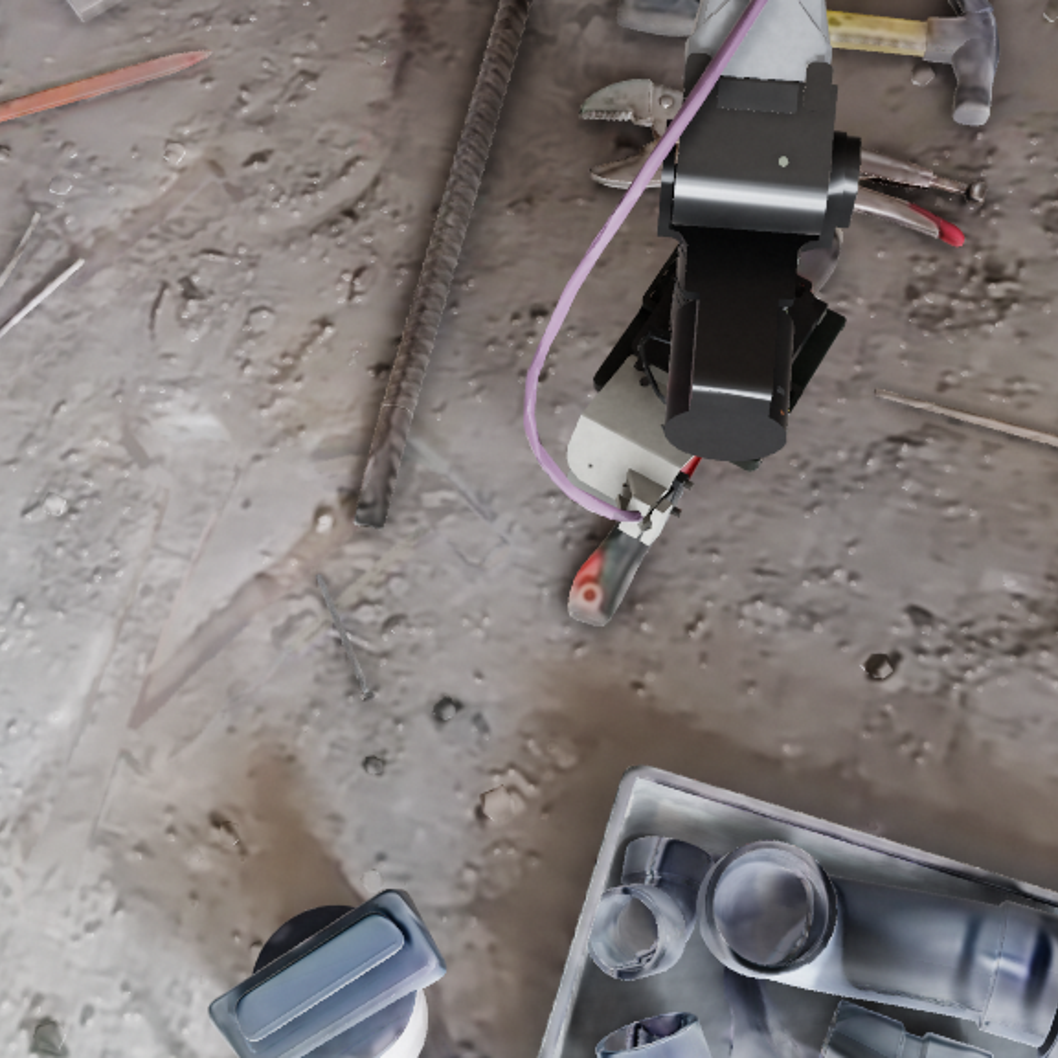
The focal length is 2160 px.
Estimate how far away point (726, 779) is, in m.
1.129
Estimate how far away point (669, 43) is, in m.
1.296
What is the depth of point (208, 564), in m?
1.183
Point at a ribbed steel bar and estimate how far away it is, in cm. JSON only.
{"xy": [434, 303], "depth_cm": 121.6}
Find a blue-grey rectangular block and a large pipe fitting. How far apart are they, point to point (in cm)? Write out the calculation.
Blue-grey rectangular block: at (375, 967), depth ≈ 98.0 cm
Large pipe fitting: at (886, 950), depth ≈ 101.7 cm
Difference in the image plane ≈ 23.9 cm
Depth difference = 101.7 - 98.0 = 3.7 cm
Total distance = √(difference in the image plane² + depth difference²) = √(23.9² + 3.7²) = 24.2 cm
